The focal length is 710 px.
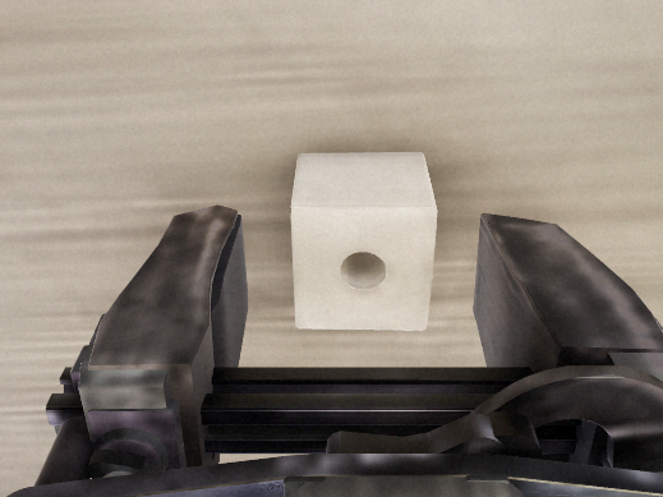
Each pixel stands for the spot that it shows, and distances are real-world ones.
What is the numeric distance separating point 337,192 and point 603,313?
0.06m

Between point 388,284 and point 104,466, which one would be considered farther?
point 388,284

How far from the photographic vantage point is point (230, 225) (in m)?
0.13

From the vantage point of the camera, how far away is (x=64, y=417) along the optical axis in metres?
0.11

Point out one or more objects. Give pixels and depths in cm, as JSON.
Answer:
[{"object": "square block", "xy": [371, 280], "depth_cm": 15.1}]

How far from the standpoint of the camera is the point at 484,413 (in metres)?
0.09

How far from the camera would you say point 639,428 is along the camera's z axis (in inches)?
3.72

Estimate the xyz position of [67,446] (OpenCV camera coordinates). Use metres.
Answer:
(-0.037, 0.028, 0.101)

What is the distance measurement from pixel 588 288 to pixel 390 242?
41mm

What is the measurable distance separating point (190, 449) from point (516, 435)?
48mm

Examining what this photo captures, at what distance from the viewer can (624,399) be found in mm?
92

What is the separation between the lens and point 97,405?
0.10 meters

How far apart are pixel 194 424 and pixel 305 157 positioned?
73 mm

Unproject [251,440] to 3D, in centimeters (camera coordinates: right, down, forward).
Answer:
(-1.2, 2.9, 10.8)

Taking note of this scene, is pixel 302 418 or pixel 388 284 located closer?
pixel 302 418

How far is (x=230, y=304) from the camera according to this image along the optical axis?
12.7 centimetres

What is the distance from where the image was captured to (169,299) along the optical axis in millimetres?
111
